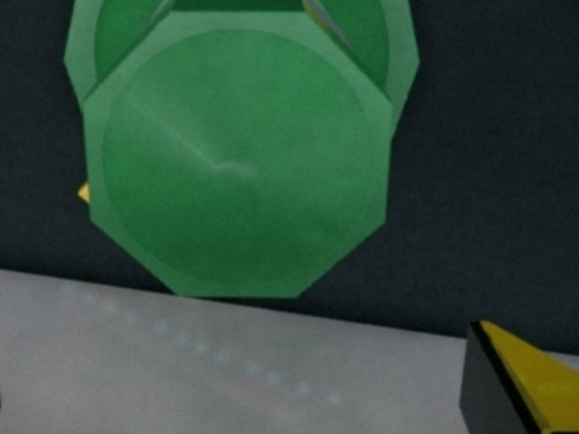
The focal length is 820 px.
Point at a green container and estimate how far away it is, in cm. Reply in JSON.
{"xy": [258, 92], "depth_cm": 15.7}
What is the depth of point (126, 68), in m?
0.16
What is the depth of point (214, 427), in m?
0.22
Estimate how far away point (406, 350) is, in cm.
28.0
